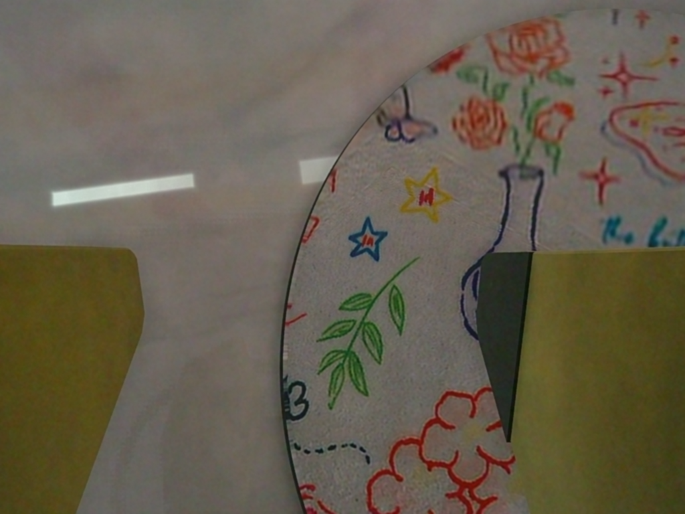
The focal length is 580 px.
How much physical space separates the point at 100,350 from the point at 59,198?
8.3 centimetres

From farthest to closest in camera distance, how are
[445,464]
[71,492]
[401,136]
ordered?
[401,136] > [445,464] > [71,492]

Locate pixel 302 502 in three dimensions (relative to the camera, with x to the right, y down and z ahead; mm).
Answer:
(-9, 53, 127)

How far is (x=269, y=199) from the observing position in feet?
0.487

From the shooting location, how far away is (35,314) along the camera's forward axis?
0.065 m

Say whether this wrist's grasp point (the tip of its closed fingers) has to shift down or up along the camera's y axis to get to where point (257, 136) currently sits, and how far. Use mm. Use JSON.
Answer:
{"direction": "up", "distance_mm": 37}

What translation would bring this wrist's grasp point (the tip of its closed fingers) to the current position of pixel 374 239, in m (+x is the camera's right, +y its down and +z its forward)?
(0.013, -0.009, 0.046)

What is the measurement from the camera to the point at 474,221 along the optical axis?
0.144m

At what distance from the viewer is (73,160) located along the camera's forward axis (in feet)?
0.498

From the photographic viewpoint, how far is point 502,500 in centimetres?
12.7

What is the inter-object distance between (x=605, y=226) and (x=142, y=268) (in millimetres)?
114

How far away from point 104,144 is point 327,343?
0.079 metres

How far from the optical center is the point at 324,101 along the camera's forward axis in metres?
0.156

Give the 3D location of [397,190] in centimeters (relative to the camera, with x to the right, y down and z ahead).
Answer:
(1.4, -1.7, 14.6)

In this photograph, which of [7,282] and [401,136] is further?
[401,136]

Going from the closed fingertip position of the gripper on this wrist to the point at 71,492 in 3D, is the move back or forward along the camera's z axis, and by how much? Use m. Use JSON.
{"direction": "back", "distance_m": 0.023}

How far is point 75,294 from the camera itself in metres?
0.074

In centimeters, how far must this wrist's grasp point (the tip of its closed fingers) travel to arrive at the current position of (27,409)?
4.5

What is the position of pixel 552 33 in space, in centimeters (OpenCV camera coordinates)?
(5.7, -6.0, 15.8)

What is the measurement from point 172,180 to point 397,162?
5.8 centimetres

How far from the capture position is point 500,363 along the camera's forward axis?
0.085m

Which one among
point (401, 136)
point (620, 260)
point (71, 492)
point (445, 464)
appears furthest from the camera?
point (401, 136)

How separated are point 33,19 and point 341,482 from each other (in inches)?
5.87

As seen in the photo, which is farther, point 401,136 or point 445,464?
point 401,136

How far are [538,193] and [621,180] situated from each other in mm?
21

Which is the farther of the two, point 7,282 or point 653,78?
point 653,78

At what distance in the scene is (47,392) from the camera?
6.8 cm
